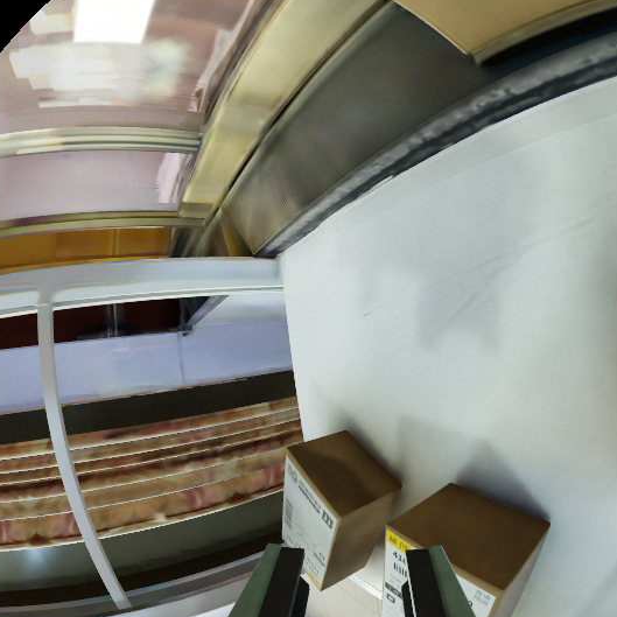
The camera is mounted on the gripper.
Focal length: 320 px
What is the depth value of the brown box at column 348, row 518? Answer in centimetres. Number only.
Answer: 19.0
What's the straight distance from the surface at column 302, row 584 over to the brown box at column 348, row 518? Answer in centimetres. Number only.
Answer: 12.8
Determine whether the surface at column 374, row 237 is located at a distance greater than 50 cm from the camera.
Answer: No
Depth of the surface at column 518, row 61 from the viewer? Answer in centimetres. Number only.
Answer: 9.9
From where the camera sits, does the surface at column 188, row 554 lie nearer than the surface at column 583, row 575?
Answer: No
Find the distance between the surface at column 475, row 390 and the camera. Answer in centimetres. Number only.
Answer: 16.9
